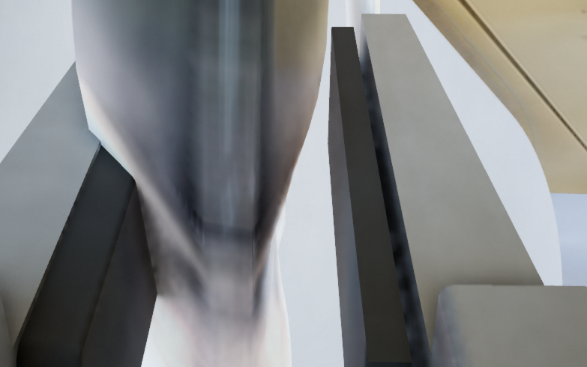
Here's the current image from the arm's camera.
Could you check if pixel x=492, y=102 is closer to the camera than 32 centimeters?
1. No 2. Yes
1
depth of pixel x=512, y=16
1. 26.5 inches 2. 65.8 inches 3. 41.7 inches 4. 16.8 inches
4
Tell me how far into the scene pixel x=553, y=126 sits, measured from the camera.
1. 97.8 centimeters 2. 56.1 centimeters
2
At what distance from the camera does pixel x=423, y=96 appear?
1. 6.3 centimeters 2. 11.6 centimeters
1
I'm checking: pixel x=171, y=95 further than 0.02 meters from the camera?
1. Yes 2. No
1
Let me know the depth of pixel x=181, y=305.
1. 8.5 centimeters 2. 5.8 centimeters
2
